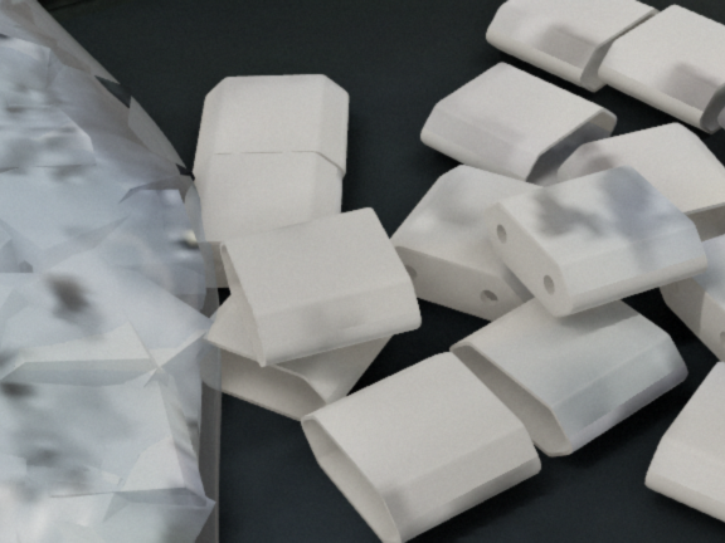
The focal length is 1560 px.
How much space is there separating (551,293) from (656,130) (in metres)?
0.069

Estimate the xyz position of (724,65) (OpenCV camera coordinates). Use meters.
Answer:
(0.087, -0.049, 0.374)

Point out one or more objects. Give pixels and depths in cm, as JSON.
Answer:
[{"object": "white housing", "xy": [285, 275], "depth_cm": 30.1}]

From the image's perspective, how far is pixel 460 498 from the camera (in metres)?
0.281

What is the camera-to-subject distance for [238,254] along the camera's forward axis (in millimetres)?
307

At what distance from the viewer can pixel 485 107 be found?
14.39 inches

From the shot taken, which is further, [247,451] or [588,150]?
[588,150]

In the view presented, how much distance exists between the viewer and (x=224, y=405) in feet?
1.031

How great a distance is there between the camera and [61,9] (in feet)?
1.406

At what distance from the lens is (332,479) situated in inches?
11.67

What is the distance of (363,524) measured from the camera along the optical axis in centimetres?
28.9

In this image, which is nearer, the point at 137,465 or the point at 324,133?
the point at 137,465

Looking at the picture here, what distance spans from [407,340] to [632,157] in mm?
68

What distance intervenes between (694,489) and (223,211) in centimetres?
12.0

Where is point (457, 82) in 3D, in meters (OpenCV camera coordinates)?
(0.024, -0.048, 0.399)

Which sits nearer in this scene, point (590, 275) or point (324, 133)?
point (590, 275)

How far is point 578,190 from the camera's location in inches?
12.53

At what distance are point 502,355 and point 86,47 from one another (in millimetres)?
174
